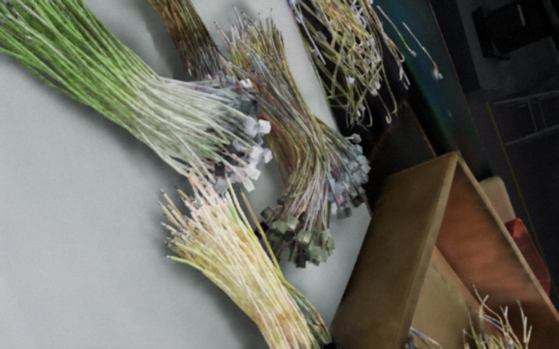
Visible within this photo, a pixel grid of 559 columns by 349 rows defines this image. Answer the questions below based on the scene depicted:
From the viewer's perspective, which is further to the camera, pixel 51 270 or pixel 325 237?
pixel 325 237

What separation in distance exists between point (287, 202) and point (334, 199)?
30 mm

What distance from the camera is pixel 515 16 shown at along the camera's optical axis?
53.3cm

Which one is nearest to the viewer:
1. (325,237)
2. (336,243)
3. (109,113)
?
(109,113)

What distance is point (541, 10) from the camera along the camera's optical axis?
1.718 ft

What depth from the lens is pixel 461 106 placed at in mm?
479

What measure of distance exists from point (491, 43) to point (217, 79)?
45.6 centimetres

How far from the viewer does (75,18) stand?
0.583ft

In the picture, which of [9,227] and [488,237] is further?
[488,237]

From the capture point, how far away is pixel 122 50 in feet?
0.616

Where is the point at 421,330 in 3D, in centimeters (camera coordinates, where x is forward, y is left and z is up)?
(32.4, -10.0, -10.9)

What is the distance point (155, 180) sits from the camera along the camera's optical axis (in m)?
0.207

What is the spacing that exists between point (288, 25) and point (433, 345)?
245mm

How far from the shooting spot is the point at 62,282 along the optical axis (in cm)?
17.1

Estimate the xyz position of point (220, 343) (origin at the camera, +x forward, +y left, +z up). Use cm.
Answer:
(21.2, 2.7, -7.7)

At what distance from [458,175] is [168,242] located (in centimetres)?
20.8

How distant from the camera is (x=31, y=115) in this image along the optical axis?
17.6 cm
